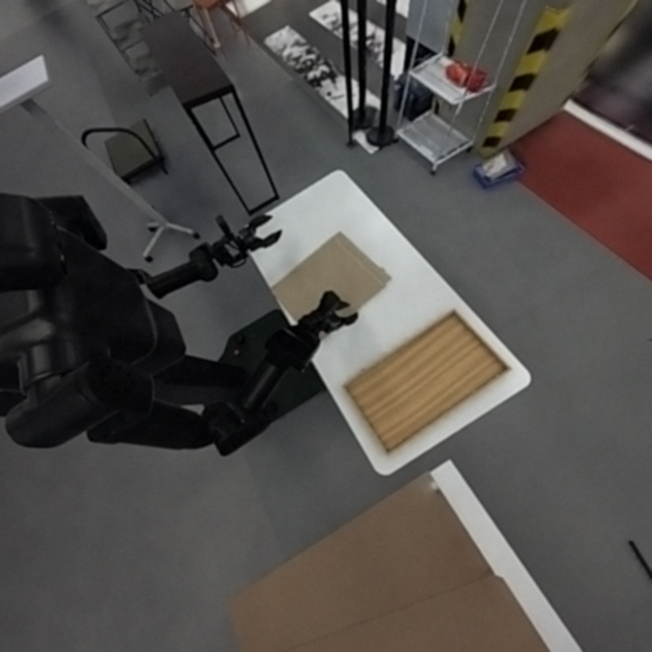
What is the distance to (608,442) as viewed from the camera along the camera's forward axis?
4.201 feet

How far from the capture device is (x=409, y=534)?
4.234ft

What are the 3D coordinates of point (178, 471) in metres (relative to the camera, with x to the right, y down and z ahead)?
(-1.018, 1.004, 1.589)

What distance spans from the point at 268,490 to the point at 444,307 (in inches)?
59.57

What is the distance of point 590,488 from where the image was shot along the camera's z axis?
1235 millimetres

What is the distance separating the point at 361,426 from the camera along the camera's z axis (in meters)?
0.79

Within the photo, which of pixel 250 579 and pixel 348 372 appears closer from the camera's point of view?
pixel 348 372

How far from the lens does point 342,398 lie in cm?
82.0

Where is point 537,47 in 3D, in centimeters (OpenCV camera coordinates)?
(124.3, -163.8, 135.1)

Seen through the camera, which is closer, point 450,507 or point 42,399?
point 42,399

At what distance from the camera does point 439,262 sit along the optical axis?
1756 millimetres

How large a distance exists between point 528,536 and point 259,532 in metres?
1.50

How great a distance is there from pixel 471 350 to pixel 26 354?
104.1 cm

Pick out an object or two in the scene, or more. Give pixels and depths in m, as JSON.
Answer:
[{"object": "rack", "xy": [448, 87], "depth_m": 1.645}, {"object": "wooden tray", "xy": [441, 373], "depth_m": 0.784}, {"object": "container", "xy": [496, 174], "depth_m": 1.832}]

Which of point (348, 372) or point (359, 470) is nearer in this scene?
point (348, 372)

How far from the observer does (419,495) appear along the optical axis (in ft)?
4.38

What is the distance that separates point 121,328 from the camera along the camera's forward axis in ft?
1.44

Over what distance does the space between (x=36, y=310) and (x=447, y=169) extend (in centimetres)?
260.4
